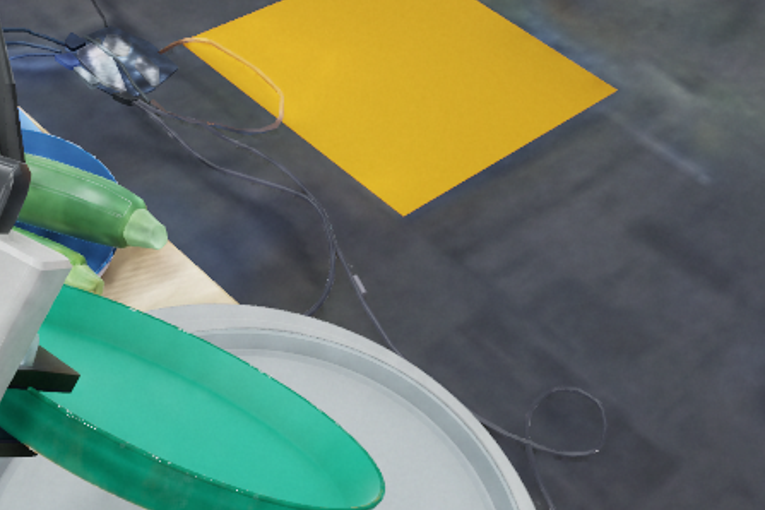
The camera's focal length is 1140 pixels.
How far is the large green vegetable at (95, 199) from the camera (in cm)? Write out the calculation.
Actual size ≈ 4.4 cm
Endpoints: (83, 241), (102, 176)
Apparent size = √((102 − 83)² + (241 − 176)²) = 68 px
Distance = focal length × actual size ÷ apparent size = 1140 × 4.4 ÷ 68 = 73.8 cm
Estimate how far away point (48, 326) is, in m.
0.496
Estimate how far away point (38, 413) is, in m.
0.356
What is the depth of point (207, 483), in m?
0.356
